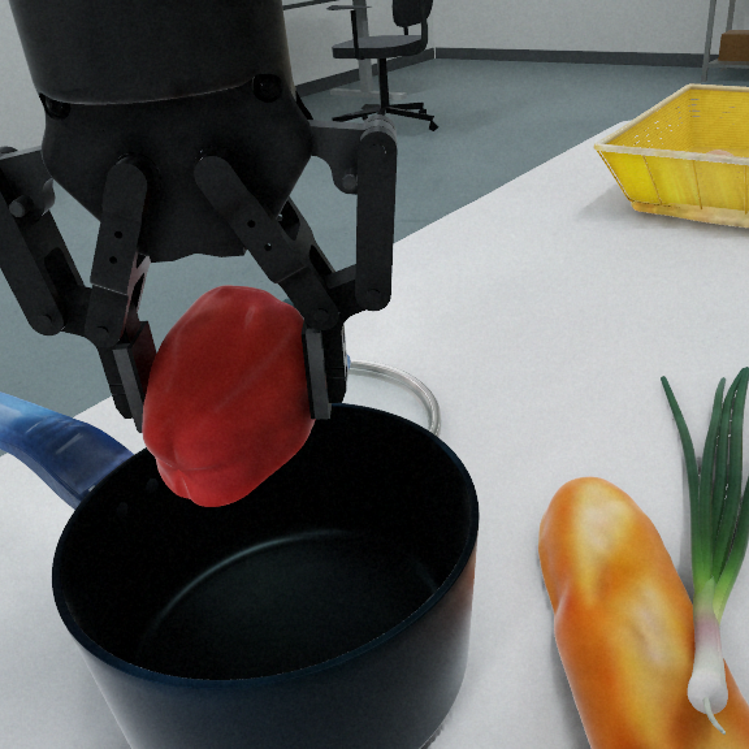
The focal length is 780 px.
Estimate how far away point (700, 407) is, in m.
0.516
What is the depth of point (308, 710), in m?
0.262
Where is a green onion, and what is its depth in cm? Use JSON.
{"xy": [717, 576], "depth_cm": 35.4}
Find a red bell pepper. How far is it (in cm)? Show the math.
Pixel: (206, 371)
Endpoints: (144, 404), (306, 385)
Span in pixels = √((306 - 144)² + (404 - 385)²) = 163 px
Real span ≈ 5.6 cm
Depth = focal length × real span / span in pixels = 780 × 5.6 / 163 = 26.8 cm
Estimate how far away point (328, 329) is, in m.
0.272
